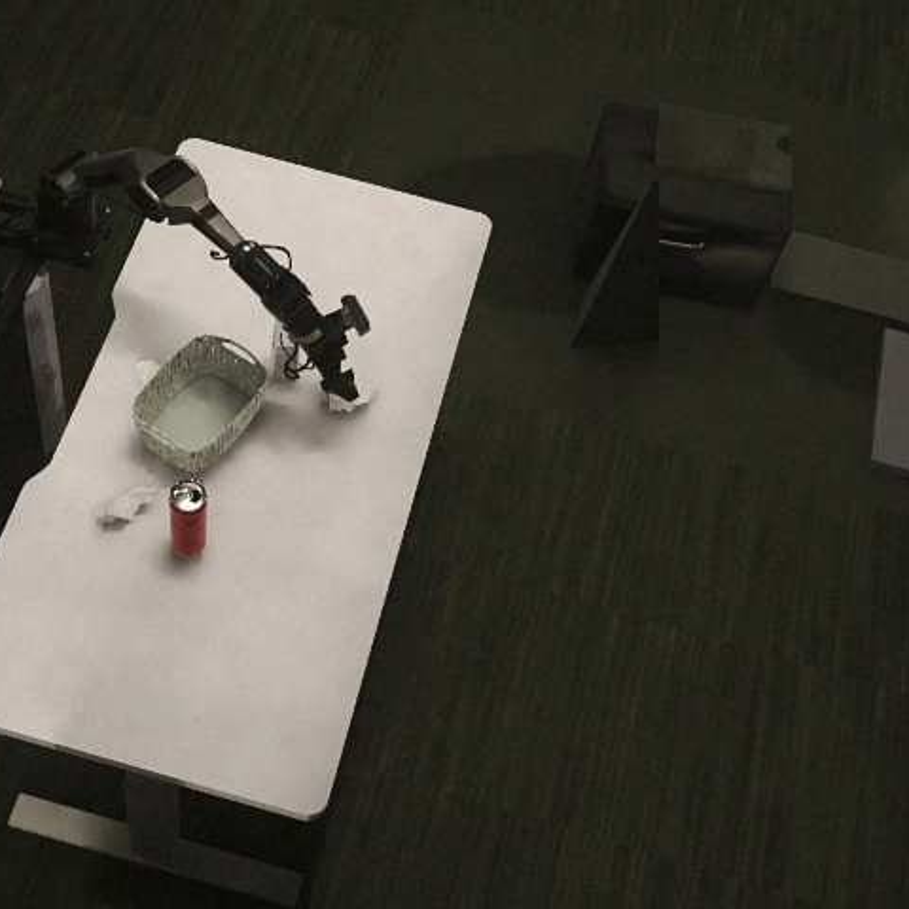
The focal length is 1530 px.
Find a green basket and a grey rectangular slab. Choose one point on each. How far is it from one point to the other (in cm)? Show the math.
Green basket: at (192, 409), depth ≈ 252.9 cm
Grey rectangular slab: at (902, 294), depth ≈ 379.8 cm
Difference across the image ≈ 164.8 cm
Depth difference = 379.8 - 252.9 = 126.9 cm
Distance = √(difference across the image² + depth difference²) = √(164.8² + 126.9²) = 208.0 cm
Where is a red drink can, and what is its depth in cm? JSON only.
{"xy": [180, 499], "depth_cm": 227.3}
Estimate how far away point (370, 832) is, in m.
2.945
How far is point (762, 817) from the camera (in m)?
3.041
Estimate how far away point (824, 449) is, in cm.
353.6
